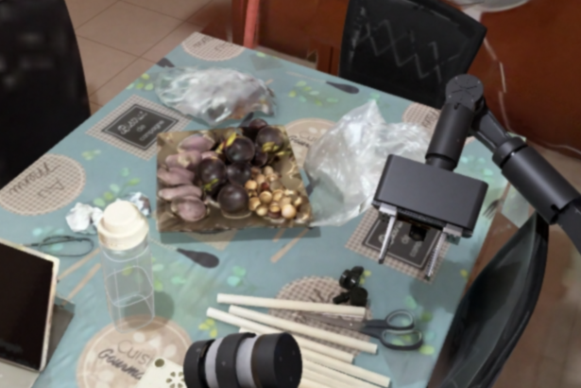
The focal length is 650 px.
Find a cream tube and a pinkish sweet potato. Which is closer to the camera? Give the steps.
Cream tube: pixel (349, 367), depth ≈ 100.7 cm
Pinkish sweet potato: pixel (200, 140), depth ≈ 131.5 cm
Compare the depths: 100.7 < 131.5
Answer: cream tube
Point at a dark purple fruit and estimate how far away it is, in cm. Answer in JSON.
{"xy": [264, 139], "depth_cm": 132.2}
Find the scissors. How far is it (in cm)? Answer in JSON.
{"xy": [367, 325], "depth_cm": 107.4}
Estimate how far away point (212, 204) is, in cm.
125.9
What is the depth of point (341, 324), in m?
1.08
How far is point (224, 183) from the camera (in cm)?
130.4
